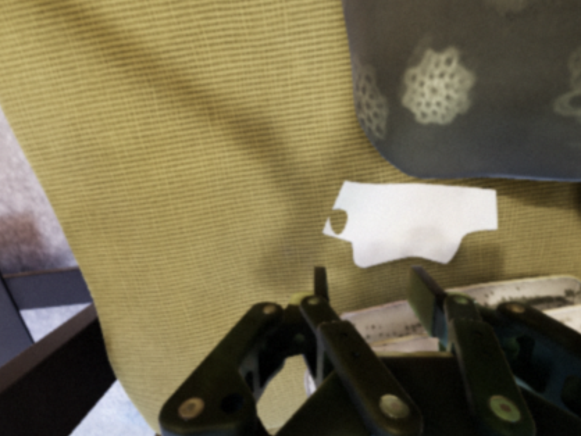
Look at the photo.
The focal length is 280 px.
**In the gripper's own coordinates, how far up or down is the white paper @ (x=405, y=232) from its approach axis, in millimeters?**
Go 17 mm down.

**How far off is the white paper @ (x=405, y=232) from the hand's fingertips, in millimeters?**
168 mm in a straight line.

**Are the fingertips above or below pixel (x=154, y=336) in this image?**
In the image, the fingertips are above pixel (x=154, y=336).

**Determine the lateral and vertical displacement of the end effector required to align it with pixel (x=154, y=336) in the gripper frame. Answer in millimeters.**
It's 219 mm left and 142 mm down.

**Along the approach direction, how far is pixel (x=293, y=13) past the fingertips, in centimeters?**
About 15.4 cm.

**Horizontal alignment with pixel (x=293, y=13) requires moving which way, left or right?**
The answer is left.

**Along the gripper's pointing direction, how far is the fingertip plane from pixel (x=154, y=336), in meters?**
0.132 m.

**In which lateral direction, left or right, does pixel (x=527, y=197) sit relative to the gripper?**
The answer is right.

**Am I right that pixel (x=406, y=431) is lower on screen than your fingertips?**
Yes.

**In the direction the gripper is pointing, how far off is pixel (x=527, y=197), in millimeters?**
157 mm or so.

